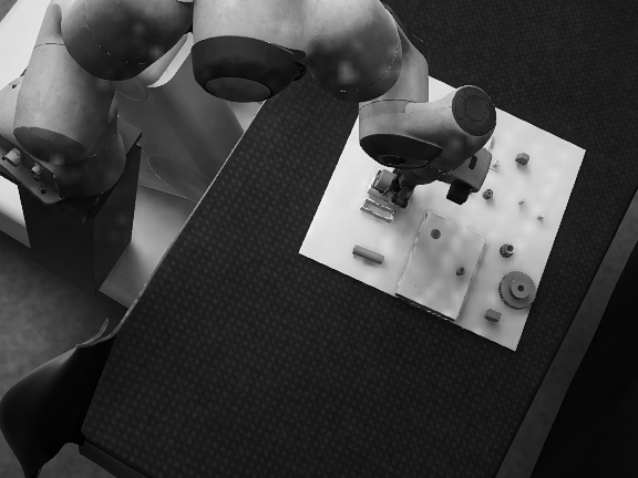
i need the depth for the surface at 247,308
approximately 1.72 m

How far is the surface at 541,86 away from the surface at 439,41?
approximately 0.20 m

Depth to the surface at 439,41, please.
approximately 1.91 m

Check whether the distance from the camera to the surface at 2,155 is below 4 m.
yep

